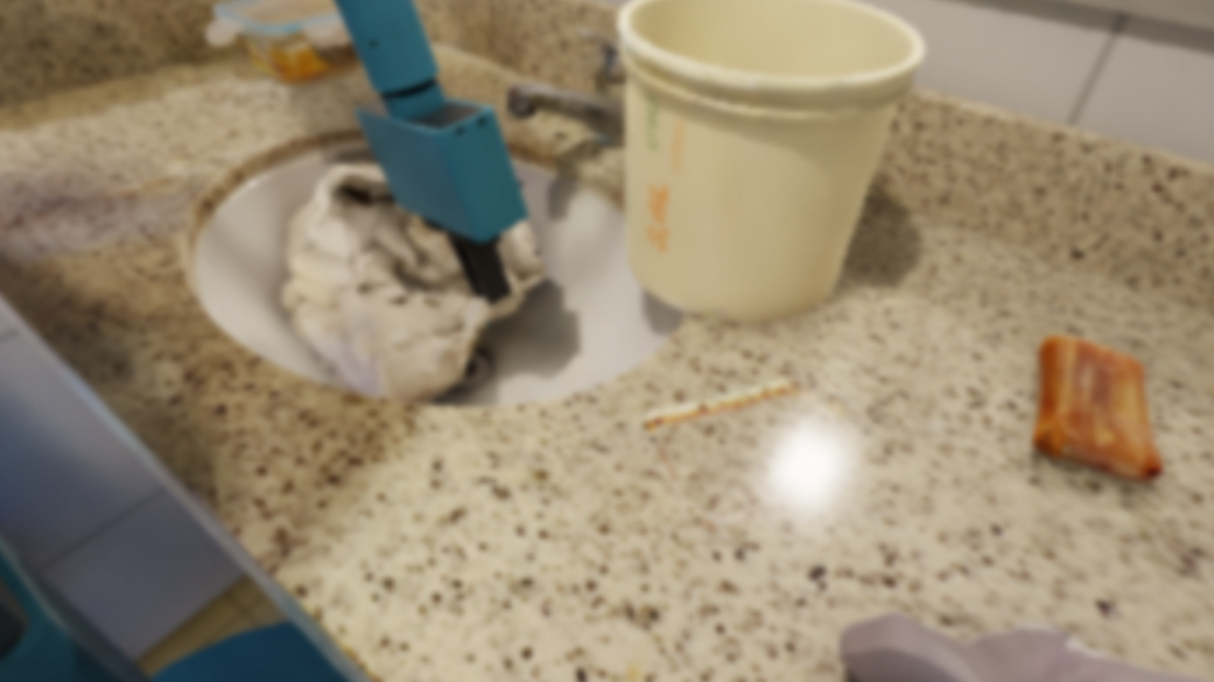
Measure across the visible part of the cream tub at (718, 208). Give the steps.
True size: about 16.4 cm
Opposite edges: (626, 152), (881, 152)
Size in pixels = 881 - 626 = 255 px
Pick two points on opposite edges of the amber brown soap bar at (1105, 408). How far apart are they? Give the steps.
True size: about 6.2 cm
Opposite edges: (1039, 404), (1146, 412)
Size in pixels = sqrt((1146 - 1039)^2 + (412 - 404)^2) = 107 px
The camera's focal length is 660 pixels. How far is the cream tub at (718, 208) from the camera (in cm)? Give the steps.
Distance from the camera = focal length * true size / size in pixels = 660 * 16.4 / 255 = 42.4 cm
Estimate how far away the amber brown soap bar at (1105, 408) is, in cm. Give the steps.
Distance from the camera = focal length * true size / size in pixels = 660 * 6.2 / 107 = 38.2 cm
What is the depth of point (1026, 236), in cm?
56.9
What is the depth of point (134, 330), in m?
0.442
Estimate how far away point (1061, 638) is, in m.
0.296
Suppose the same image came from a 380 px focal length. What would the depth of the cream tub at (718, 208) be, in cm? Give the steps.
Distance from the camera = focal length * true size / size in pixels = 380 * 16.4 / 255 = 24.4 cm
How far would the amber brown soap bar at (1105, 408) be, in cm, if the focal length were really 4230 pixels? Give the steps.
Distance from the camera = focal length * true size / size in pixels = 4230 * 6.2 / 107 = 245.1 cm
